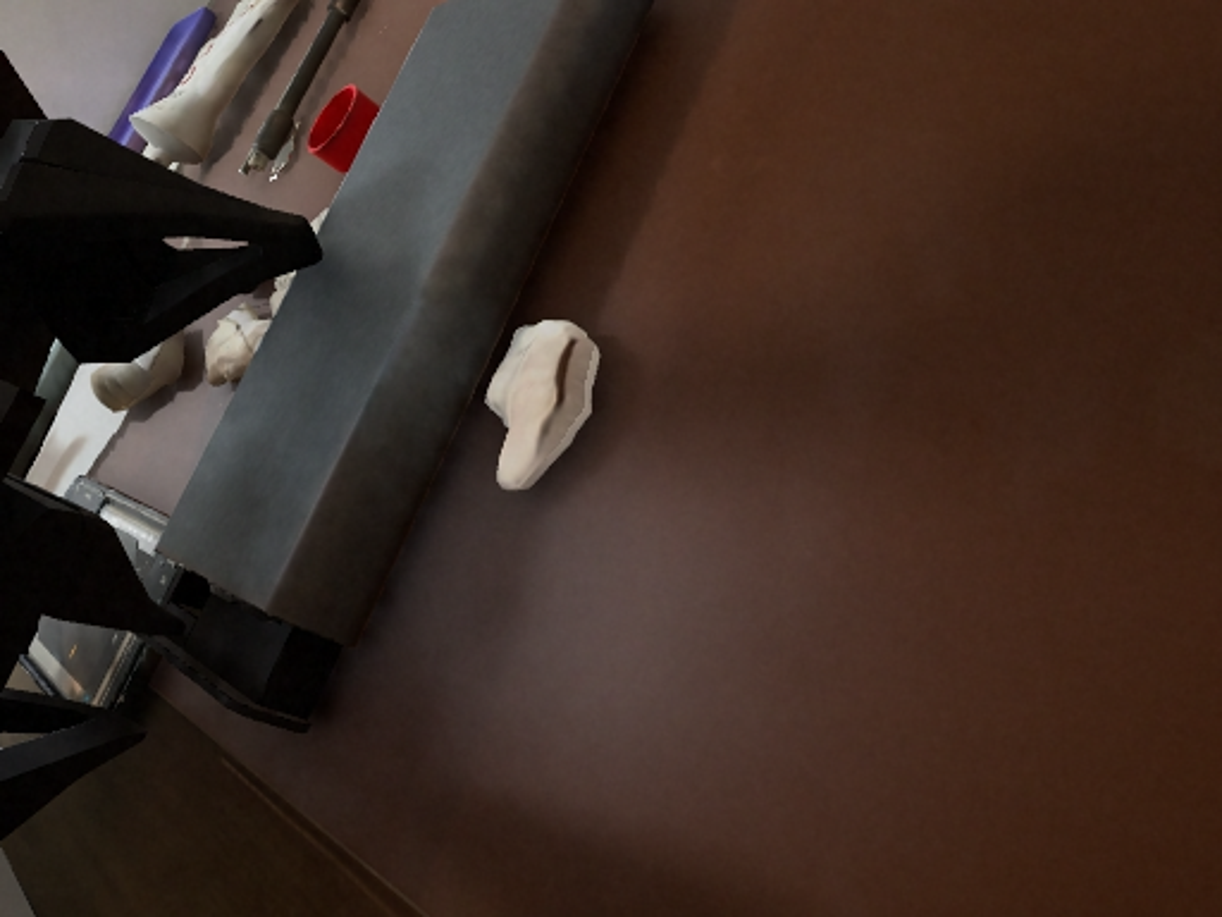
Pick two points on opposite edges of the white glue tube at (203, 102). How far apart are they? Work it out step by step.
Physical span ≈ 9.3 cm
Opposite edges: (157, 147), (279, 30)
Span in the image = sqrt((279 - 157)^2 + (147 - 30)^2) = 169 px
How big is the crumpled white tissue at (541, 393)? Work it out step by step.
Physical span ≈ 4.1 cm
Opposite edges: (498, 481), (576, 324)
Span in the image = sqrt((576 - 498)^2 + (481 - 324)^2) = 175 px
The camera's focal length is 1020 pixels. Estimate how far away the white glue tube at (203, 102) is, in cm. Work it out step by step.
Depth = focal length * physical span / span in the image = 1020 * 9.3 / 169 = 56.1 cm
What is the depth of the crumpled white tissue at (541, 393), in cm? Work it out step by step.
Depth = focal length * physical span / span in the image = 1020 * 4.1 / 175 = 23.9 cm
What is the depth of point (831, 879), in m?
0.148
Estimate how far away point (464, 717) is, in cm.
21.8
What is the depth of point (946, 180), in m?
0.192
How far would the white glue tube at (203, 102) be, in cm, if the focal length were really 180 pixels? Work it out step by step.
Depth = focal length * physical span / span in the image = 180 * 9.3 / 169 = 9.9 cm
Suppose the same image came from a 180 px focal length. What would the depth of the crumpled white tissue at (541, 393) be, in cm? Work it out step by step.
Depth = focal length * physical span / span in the image = 180 * 4.1 / 175 = 4.2 cm
